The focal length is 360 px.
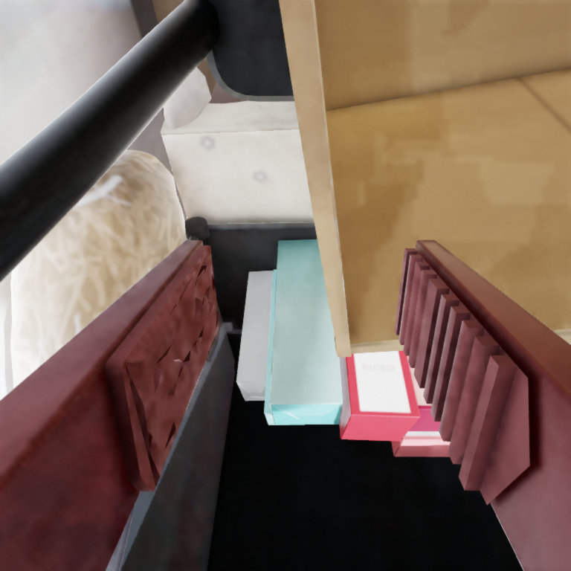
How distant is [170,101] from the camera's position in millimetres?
347

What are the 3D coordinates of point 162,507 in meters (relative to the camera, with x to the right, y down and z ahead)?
(-0.107, 0.193, 0.316)

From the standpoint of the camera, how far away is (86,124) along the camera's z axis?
0.184 m

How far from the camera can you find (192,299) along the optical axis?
0.064 metres

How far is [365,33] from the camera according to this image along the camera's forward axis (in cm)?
26.9

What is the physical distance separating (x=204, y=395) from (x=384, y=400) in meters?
0.243

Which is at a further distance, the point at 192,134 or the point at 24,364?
the point at 192,134

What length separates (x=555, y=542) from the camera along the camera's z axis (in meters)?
0.035

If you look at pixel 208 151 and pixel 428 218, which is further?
pixel 208 151

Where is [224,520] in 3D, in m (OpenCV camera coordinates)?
(-0.083, 0.319, 0.495)

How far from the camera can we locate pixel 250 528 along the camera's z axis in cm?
48.8

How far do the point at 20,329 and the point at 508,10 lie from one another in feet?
1.381

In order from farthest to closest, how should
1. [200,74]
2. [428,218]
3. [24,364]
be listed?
[200,74], [24,364], [428,218]

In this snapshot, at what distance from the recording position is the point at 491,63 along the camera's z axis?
28.2cm

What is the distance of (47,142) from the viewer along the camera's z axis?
17.3 cm

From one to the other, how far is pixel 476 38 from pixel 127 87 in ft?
0.820

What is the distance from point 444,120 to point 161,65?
7.81 inches

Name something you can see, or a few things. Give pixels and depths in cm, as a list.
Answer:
- grey box (257, 372): 36.6 cm
